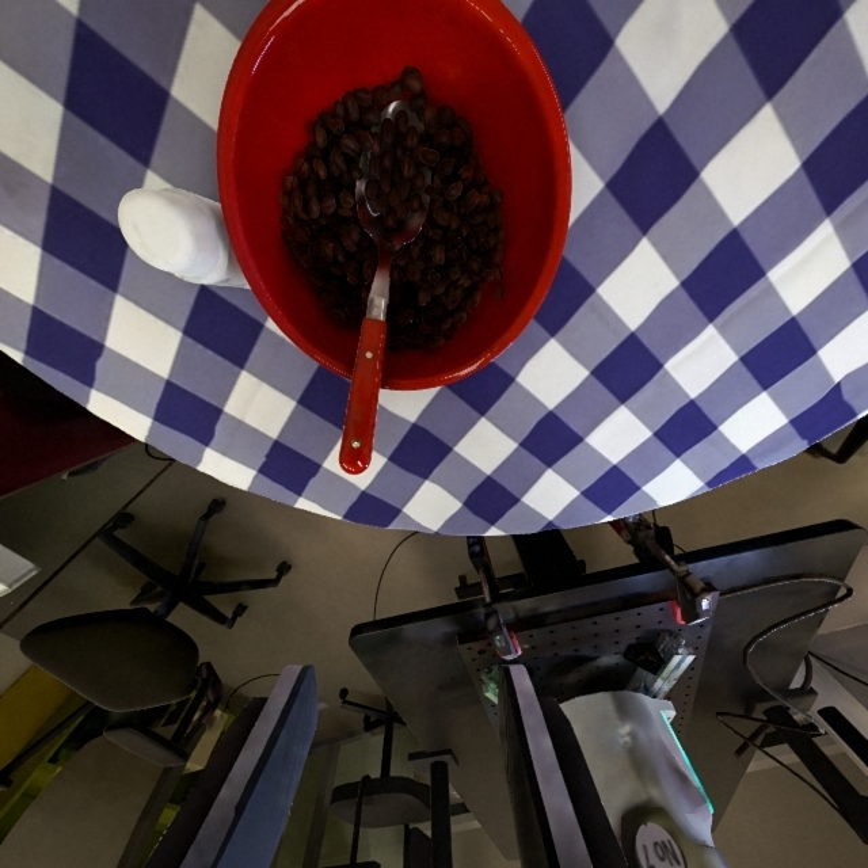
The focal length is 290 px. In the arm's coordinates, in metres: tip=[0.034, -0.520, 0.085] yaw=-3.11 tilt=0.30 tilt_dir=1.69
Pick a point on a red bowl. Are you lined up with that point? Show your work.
Red bowl: pixel (375, 35)
Going straight down, the gripper lands at: (418, 420)
Offset right in the image ≈ -0.013 m
Offset up in the image ≈ 0.196 m
Image right, in the arm's axes = (cos(yaw), sin(yaw)) = (cos(-3.11), sin(-3.11)) = (-1.000, -0.032)
Image up, in the arm's axes = (-sin(yaw), cos(yaw)) = (0.032, -1.000)
Move = offset right × image right + offset up × image up = -0.013 × (-1.000, -0.032) + 0.196 × (0.032, -1.000) = (0.019, -0.196) m
Goal = tip + move = (0.034, -0.520) + (0.019, -0.196) = (0.053, -0.716) m
Length of the move = √(0.019² + (-0.196)²) = 0.197 m
Lined up (within 0.02 m)? 0.197 ≥ 0.02, so no
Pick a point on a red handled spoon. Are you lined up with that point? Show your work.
Red handled spoon: pixel (357, 446)
Going straight down, the gripper lands at: (418, 420)
Offset right in the image ≈ -0.031 m
Offset up in the image ≈ 0.022 m (as if seen from straight overhead; perspective puts the point's pixel below the landing spot)
Image right, in the arm's axes = (cos(yaw), sin(yaw)) = (cos(-3.11), sin(-3.11)) = (-1.000, -0.032)
Image up, in the arm's axes = (-sin(yaw), cos(yaw)) = (0.032, -1.000)
Move = offset right × image right + offset up × image up = -0.031 × (-1.000, -0.032) + 0.022 × (0.032, -1.000) = (0.032, -0.021) m
Goal = tip + move = (0.034, -0.520) + (0.032, -0.021) = (0.066, -0.541) m
Length of the move = √(0.032² + (-0.021)²) = 0.038 m
Lined up (within 0.02 m)? 0.038 ≥ 0.02, so no
